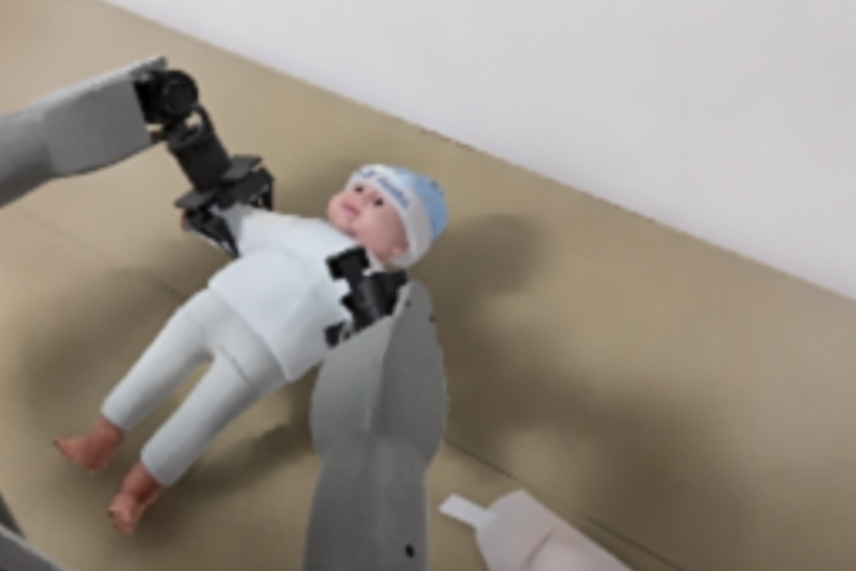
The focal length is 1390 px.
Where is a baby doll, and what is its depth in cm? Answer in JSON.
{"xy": [250, 347], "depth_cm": 150.4}
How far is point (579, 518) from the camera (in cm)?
145.9
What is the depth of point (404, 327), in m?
1.255
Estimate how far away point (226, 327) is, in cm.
153.8
